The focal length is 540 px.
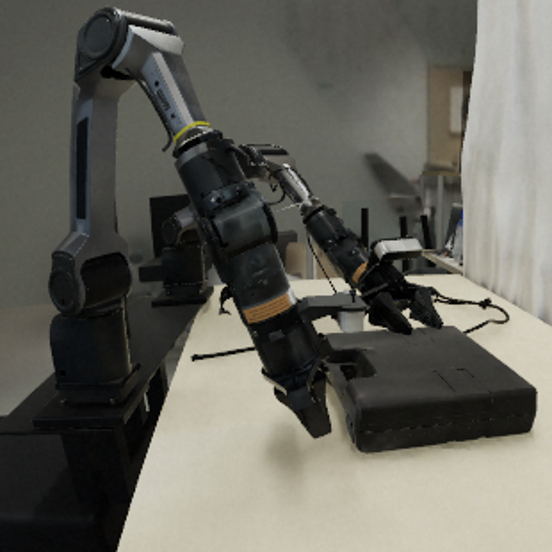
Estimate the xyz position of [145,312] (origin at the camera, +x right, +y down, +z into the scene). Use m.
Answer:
(-0.285, 0.073, 1.166)

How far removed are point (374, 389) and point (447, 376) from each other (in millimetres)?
94

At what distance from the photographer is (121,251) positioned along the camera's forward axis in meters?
0.652

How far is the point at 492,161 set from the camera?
122.2 cm

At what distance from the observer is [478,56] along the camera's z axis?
4.212 ft

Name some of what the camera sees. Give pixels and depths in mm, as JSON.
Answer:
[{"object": "black case", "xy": [417, 390], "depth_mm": 557}]

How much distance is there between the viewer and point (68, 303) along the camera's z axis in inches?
23.68

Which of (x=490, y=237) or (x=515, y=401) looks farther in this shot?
(x=490, y=237)

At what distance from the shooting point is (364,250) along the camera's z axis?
91.8cm

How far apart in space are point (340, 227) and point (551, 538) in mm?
632

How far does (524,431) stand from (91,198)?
0.555 metres

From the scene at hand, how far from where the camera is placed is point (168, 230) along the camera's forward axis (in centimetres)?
119.8

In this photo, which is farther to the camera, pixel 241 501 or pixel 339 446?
pixel 339 446

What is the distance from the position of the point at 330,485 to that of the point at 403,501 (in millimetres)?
74

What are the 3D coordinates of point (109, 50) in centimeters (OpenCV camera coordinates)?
(-17.0, -23.2, 50.9)

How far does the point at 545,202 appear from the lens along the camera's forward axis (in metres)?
1.027

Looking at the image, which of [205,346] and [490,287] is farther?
[490,287]

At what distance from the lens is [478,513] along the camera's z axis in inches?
16.50
